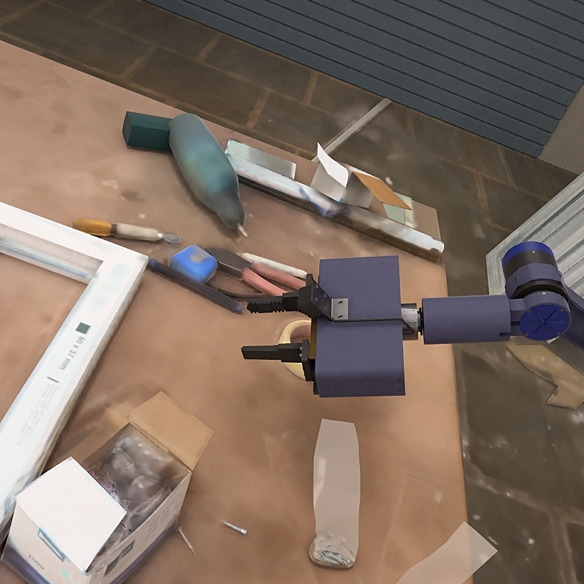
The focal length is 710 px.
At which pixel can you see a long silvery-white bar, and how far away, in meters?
(428, 246), 1.194 meters

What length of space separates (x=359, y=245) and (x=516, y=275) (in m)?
0.475

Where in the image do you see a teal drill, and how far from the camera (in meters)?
[216, 194], 1.052 meters

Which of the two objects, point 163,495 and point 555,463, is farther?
point 555,463

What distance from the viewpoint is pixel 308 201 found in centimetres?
119.2

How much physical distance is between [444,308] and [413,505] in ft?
0.740

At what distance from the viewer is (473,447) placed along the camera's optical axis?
2.070 meters

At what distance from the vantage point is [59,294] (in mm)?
824

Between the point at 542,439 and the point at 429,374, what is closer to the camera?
the point at 429,374

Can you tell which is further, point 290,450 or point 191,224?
point 191,224

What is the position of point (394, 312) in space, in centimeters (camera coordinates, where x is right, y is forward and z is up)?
(10.0, 69.1, -2.0)

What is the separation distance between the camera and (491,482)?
6.497ft

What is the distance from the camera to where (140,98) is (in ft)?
4.327

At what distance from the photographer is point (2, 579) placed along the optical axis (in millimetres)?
549

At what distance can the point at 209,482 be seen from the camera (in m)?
0.689

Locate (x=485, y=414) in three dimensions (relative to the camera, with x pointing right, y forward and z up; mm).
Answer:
(603, 2214, -384)

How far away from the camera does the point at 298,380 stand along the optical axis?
85.2 cm

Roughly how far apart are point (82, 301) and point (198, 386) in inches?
6.16

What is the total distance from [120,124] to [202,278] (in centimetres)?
43.4
